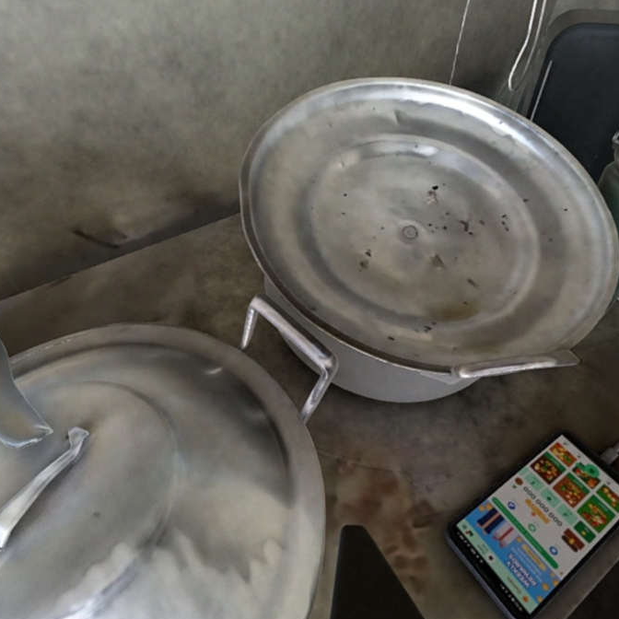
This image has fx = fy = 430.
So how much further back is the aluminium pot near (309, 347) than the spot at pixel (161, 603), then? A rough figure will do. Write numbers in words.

Eight centimetres

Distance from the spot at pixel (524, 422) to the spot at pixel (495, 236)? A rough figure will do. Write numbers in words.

Nineteen centimetres

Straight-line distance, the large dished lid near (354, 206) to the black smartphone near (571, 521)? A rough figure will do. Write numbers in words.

Thirty-four centimetres

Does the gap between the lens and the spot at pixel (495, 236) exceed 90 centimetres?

No

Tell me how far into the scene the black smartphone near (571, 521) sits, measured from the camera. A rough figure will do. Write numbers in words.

Thirty-seven centimetres

